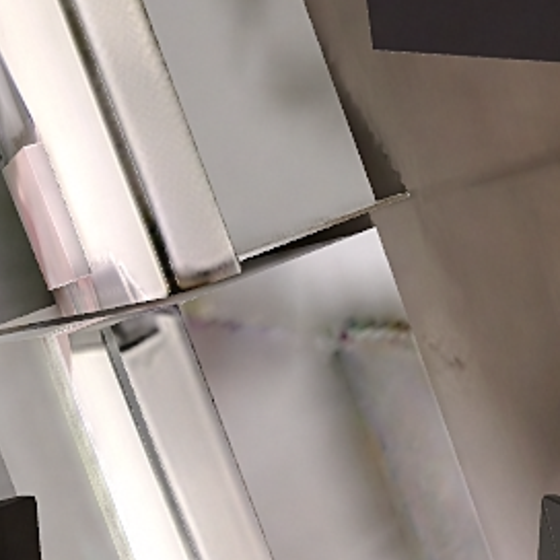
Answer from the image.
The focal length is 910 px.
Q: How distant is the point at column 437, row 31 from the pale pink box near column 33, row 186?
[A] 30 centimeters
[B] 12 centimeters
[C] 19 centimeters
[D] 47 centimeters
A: [A]
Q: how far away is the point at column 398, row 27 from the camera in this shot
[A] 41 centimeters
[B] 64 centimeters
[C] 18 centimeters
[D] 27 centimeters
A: [D]
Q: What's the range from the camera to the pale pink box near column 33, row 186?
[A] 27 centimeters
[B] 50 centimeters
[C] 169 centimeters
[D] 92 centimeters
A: [B]
